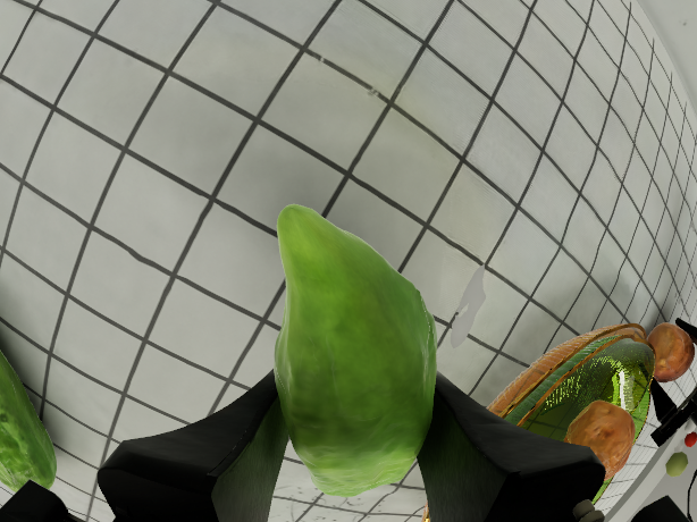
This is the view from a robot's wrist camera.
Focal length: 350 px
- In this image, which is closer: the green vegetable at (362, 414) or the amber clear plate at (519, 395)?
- The green vegetable
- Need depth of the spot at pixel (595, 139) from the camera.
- 0.19 m
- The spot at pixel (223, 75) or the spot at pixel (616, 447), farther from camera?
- The spot at pixel (616, 447)
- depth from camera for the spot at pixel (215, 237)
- 0.14 m
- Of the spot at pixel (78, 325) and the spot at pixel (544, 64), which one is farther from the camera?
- The spot at pixel (544, 64)
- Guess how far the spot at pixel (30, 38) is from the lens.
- 0.09 m
